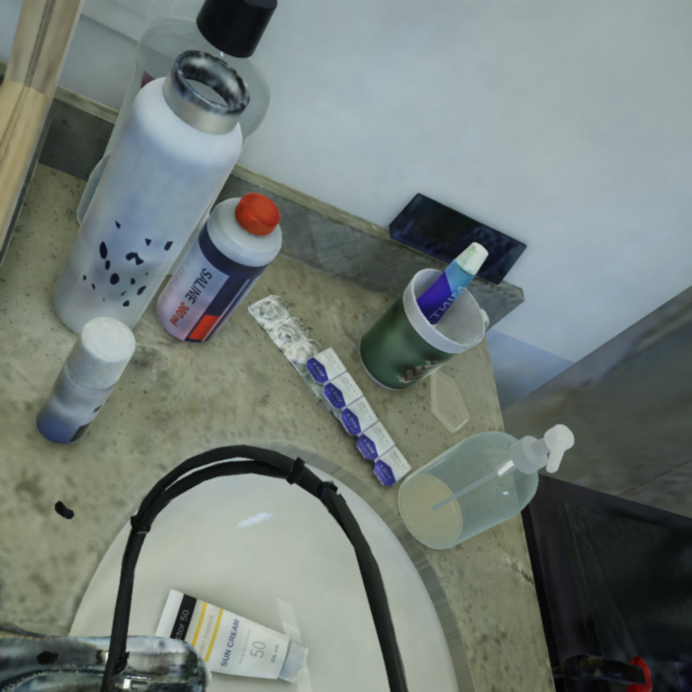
<question>Estimate the camera's range to the white tube at (215, 642).</question>
<answer>Around 24.3 inches.</answer>
<question>Please report the distance between the lens and the phone at (441, 221).</question>
<answer>That's 28.8 inches.</answer>
<question>What distance separates the small cylindrical container at (60, 412) from the camera?</question>
<answer>Its depth is about 18.8 inches.</answer>
<question>The spot at (532, 564) — depth?</question>
<answer>29.0 inches from the camera.</answer>
<question>the camera and the large white bottle at (199, 138) more than 20 inches apart?</question>
<answer>no</answer>
<question>how far away is the spot at (550, 40) from the camera in this shot</question>
<answer>That's 22.9 inches.</answer>
<question>How much distance separates the camera from the clear soap pump bottle at (460, 505)?</question>
<answer>23.2 inches, roughly.</answer>
